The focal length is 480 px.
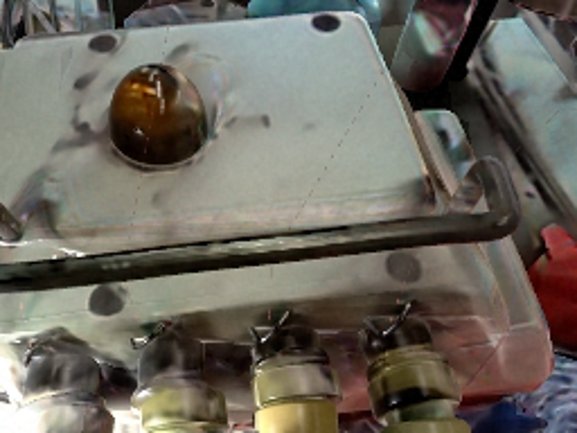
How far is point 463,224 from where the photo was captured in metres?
0.097

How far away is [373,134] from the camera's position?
13.5cm

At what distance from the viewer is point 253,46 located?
15.3 centimetres

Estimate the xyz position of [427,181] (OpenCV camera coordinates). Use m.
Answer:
(0.032, -0.008, 0.128)

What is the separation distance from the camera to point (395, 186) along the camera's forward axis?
126 mm

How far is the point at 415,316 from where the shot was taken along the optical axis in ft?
0.420

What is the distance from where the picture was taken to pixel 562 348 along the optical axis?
12.45 inches

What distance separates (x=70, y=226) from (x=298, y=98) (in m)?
0.072

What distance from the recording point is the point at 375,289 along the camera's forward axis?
0.121 m

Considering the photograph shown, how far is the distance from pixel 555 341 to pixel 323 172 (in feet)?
0.838

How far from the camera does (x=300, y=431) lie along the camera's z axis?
0.105 metres

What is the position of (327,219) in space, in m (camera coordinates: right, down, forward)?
(0.008, 0.001, 0.120)

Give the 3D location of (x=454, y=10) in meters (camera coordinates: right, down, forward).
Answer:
(0.122, -0.160, 0.419)

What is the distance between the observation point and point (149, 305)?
110 millimetres
